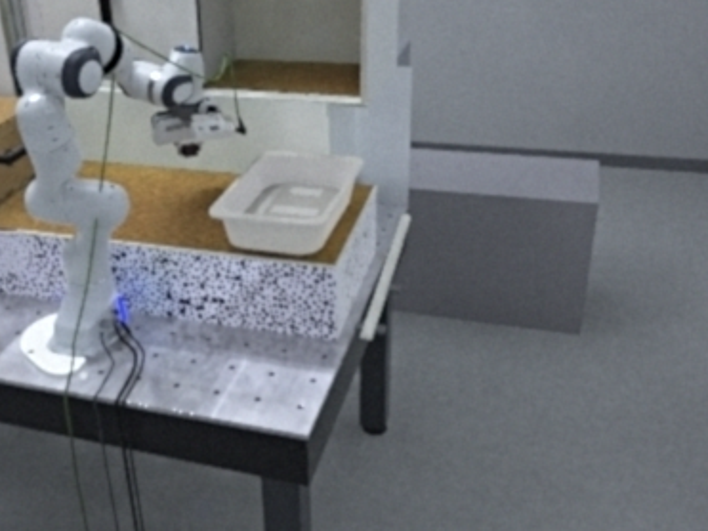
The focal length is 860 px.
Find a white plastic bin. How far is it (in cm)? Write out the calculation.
Pixel: (304, 197)
Edge pixels: (219, 197), (345, 206)
Span in the image = sqrt((345 - 219)^2 + (206 - 197)^2) = 126 px
Physical span: about 31.1 cm
Distance from the camera = focal length * physical span / span in the image = 860 * 31.1 / 126 = 212.3 cm
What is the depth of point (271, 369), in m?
1.956
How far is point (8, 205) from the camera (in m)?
2.387
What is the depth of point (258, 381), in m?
1.921
